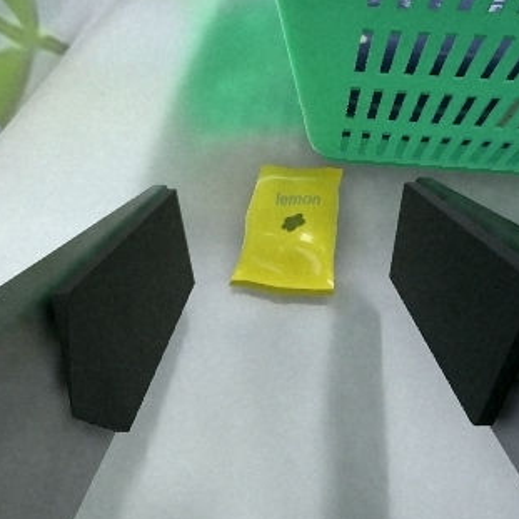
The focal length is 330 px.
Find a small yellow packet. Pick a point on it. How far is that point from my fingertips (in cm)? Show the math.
Where the fingertips would meet: at (292, 233), depth ≈ 9.2 cm
Small yellow packet: at (304, 256), depth ≈ 11.3 cm
Forward = object depth − fingertip depth = 11.3 − 9.2 = 2.1 cm
Right of the fingertips ≈ 0.5 cm
Down from the fingertips ≈ 0.4 cm
Total distance = √(forward² + right² + down²) = √(2.1² + 0.5² + 0.4²) = 2.2 cm
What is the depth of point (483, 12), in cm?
8.3
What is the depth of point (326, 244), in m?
0.12
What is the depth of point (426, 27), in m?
0.09
